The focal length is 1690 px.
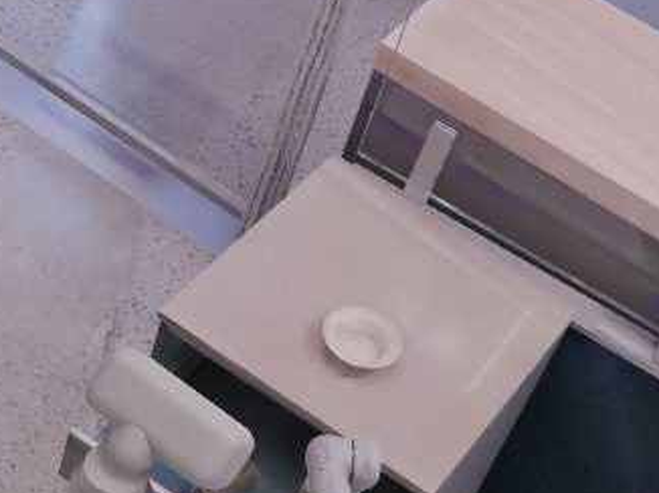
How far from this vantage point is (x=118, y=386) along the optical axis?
7.574 feet

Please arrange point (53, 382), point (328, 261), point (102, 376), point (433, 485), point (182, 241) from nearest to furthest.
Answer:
point (102, 376) → point (433, 485) → point (328, 261) → point (53, 382) → point (182, 241)

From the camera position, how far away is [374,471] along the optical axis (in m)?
2.793

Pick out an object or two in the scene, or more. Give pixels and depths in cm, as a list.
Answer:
- white bowl (348, 324): 320.7 cm

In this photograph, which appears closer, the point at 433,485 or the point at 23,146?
the point at 433,485

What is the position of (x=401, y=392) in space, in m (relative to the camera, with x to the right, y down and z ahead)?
(0.134, 0.273, 3.148)

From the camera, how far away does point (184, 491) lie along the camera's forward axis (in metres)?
3.132

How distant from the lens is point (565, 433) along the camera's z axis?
12.192 feet

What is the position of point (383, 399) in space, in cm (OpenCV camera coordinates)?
(9.9, 28.2, 312.6)

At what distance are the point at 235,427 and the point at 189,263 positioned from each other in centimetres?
219.4

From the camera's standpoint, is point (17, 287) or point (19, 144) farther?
point (19, 144)

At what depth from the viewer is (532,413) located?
3731mm

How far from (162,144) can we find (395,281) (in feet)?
4.930

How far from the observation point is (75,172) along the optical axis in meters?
4.585

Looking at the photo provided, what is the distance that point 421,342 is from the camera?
10.677ft

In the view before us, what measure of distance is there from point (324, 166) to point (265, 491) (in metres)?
0.732

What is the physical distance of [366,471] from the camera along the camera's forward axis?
9.152 ft

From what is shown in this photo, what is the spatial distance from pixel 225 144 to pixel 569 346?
1.569 meters
